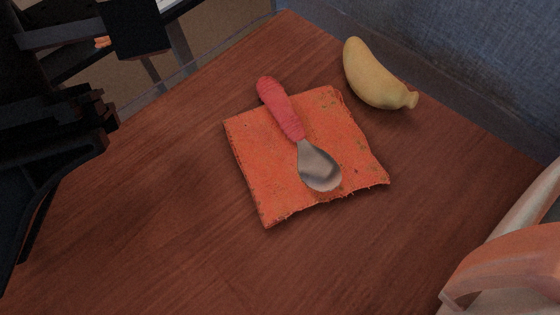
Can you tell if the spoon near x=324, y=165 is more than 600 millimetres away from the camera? No.
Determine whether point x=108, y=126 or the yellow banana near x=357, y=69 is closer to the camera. point x=108, y=126
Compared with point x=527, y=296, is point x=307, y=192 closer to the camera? No.
